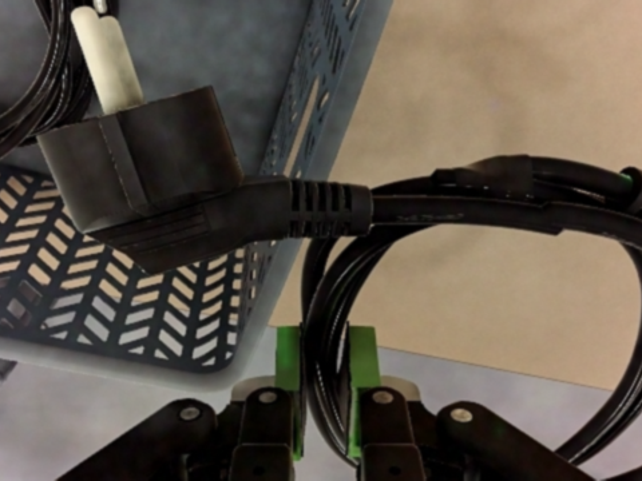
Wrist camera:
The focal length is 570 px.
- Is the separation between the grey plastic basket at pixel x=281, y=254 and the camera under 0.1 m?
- no
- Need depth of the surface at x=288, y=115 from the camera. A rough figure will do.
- about 0.27 m
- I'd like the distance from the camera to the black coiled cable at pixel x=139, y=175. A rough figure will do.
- about 0.10 m
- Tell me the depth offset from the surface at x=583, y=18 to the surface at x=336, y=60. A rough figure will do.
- about -0.10 m
